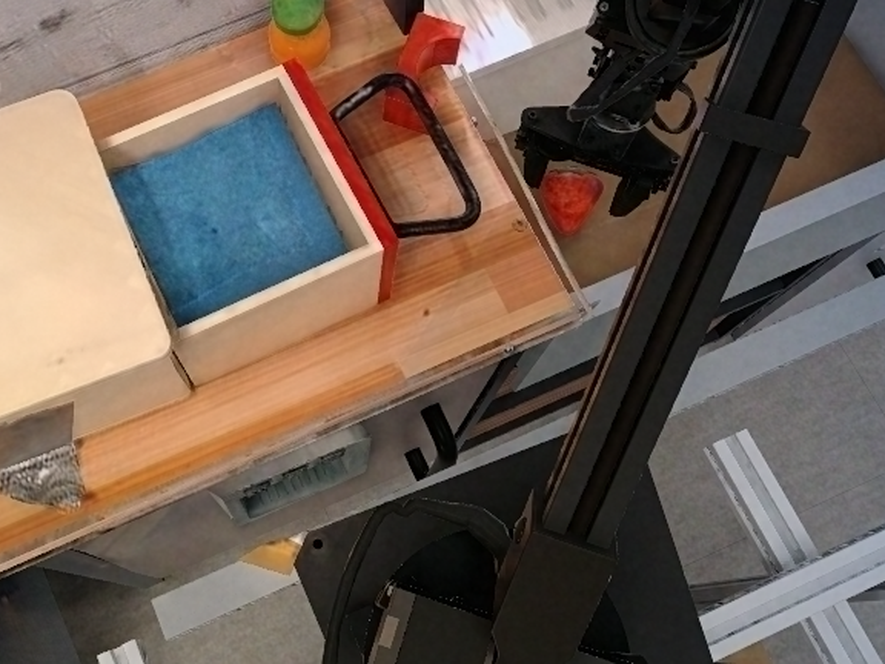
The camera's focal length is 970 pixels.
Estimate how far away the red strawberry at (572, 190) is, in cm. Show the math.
Real size ≈ 3.9 cm
Edges: (548, 215), (591, 172)
Size in the image = √((591 - 548)² + (215 - 172)²) = 61 px
Depth = focal length · real size / size in the image = 970 · 3.9 / 61 = 62.0 cm
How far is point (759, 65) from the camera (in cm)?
23.1
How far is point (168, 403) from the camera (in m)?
0.54
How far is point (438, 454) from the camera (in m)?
0.72
